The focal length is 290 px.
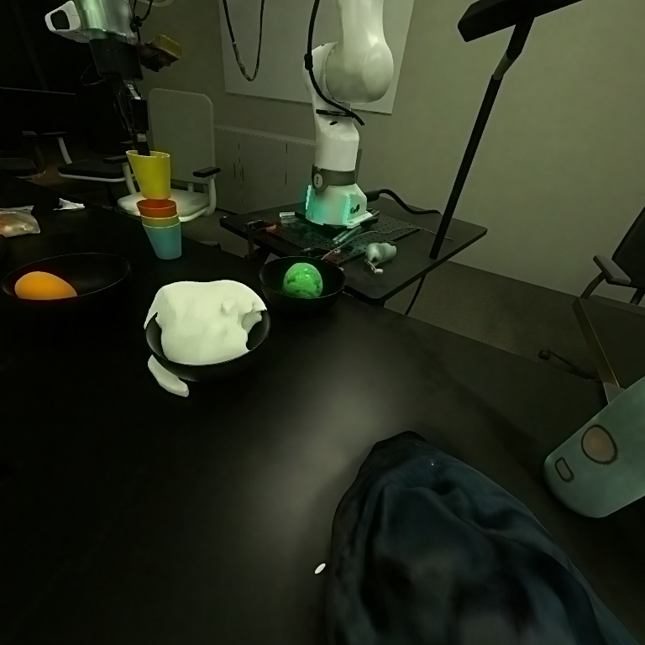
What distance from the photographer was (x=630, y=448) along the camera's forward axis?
0.852 ft

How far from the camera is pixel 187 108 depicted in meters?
1.829

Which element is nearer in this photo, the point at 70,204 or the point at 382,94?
the point at 382,94

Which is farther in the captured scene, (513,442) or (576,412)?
(576,412)

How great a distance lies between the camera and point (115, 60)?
0.507 m

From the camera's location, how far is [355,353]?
19.50 inches

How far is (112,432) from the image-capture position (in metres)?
0.340

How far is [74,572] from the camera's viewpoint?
0.241 m

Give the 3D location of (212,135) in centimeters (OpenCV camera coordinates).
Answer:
(-72.2, -122.2, 188.0)

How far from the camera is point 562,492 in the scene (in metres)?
0.321

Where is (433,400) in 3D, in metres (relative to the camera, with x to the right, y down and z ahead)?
(0.167, 0.117, 0.431)

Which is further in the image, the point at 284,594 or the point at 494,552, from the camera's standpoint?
the point at 284,594

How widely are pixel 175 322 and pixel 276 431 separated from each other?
210mm

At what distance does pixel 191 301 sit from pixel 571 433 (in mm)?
581

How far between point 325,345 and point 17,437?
0.403 metres

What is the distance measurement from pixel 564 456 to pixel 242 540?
35.3 cm

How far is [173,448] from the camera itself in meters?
0.333
